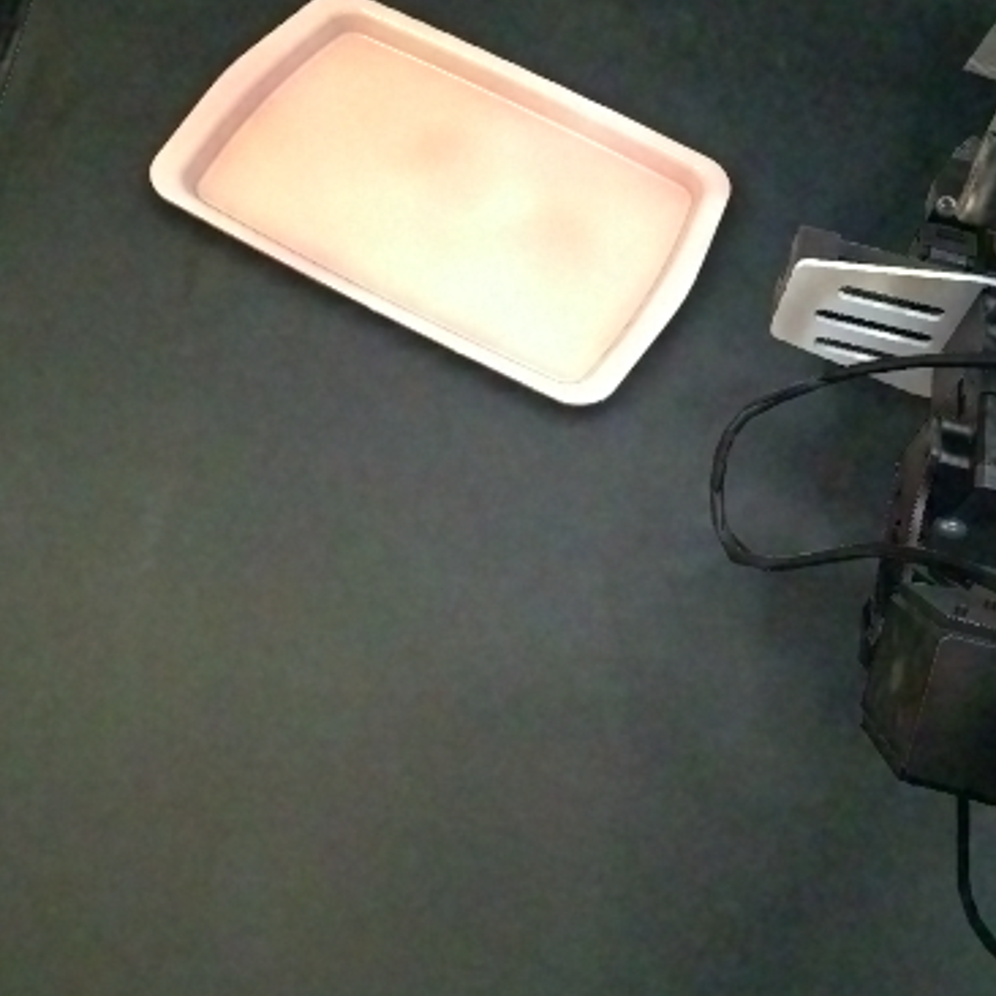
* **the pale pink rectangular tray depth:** 20.2 inches
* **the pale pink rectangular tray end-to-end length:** 8.9 inches
